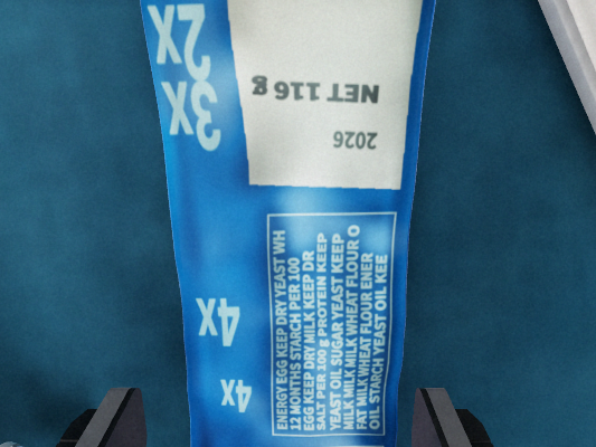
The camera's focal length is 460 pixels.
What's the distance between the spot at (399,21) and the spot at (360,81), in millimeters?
12 millimeters

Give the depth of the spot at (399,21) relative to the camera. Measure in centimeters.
8.2 centimeters

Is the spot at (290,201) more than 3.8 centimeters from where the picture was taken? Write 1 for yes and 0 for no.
1

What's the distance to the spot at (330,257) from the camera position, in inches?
3.8 inches

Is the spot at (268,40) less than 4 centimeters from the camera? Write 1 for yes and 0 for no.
0

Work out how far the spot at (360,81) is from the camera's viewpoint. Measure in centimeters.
8.5 centimeters

